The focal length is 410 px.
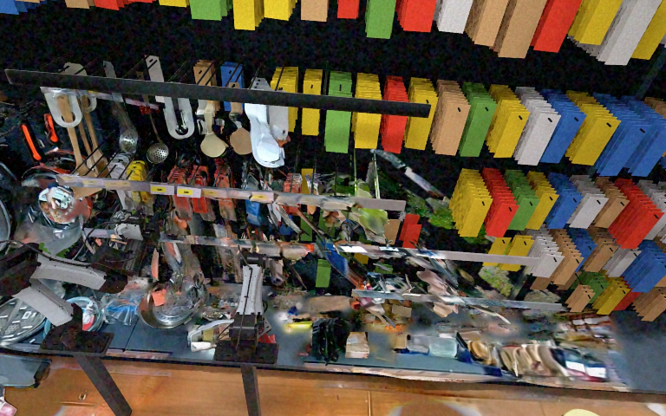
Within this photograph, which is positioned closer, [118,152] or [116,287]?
[116,287]

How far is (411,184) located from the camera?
162.7 cm

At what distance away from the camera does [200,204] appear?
141.7cm

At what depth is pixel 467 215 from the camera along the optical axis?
142.0cm

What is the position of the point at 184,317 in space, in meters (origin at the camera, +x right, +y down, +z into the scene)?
(-0.703, 0.518, 1.927)

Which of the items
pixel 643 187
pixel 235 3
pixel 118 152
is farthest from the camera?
pixel 643 187

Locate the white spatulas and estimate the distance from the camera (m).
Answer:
[255, 112], 1.196 m

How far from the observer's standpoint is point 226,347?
1365mm

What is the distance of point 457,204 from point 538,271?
42.1 cm

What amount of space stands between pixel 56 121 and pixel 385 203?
1.010m

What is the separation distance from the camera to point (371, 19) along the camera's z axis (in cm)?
102.6

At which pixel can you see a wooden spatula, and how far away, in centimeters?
(62, 103), 117.0 centimeters

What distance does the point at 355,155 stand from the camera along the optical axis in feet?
5.061

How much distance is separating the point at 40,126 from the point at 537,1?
1.654 metres

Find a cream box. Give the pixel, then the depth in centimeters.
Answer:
[361,341], 184.3 centimeters

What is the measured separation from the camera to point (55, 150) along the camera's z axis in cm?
150.6

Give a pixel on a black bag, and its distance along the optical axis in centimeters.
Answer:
(324, 334), 181.6 centimeters

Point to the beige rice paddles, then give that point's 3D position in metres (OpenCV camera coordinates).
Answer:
(212,145), at (-0.376, -0.196, 1.269)

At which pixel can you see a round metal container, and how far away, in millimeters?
(186, 299), 1996 millimeters

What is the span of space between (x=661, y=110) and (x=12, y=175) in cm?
221.9

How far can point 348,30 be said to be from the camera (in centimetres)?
123.6

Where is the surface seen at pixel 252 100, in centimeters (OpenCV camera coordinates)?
(-20.9, -27.9, 106.3)

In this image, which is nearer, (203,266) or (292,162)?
(292,162)
